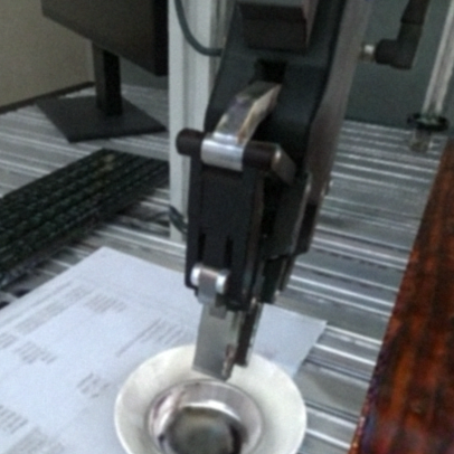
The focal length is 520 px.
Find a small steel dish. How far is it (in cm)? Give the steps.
Position in the image: (229, 426)
Edge pixels: (143, 427), (266, 427)
Apparent span = 266 - 143 = 123 px
Physical span ≈ 6.4 cm
Depth = focal length · physical span / apparent span = 520 · 6.4 / 123 = 27.1 cm
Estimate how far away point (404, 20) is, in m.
0.25
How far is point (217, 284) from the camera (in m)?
0.22
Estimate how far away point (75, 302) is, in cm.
39.7
